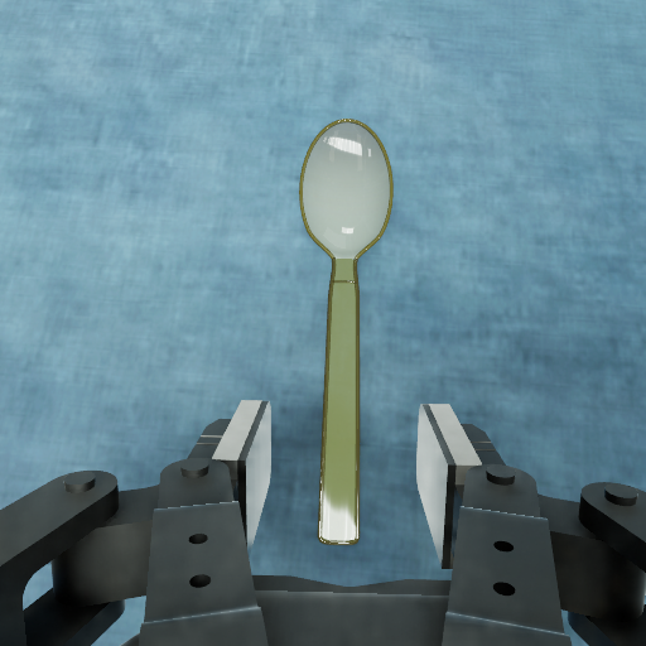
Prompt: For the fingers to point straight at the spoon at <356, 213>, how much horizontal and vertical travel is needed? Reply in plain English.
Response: 0.4 cm to the right and 5.2 cm up in the end effector's frame.

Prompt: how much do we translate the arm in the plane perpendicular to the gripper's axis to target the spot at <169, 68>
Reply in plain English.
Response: Shift it 6.6 cm to the left and 10.5 cm up.

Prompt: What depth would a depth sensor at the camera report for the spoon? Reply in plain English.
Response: Approximately 21.3 cm.

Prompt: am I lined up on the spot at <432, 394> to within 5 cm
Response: yes

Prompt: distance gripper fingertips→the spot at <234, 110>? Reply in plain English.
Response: 13.8 cm away.

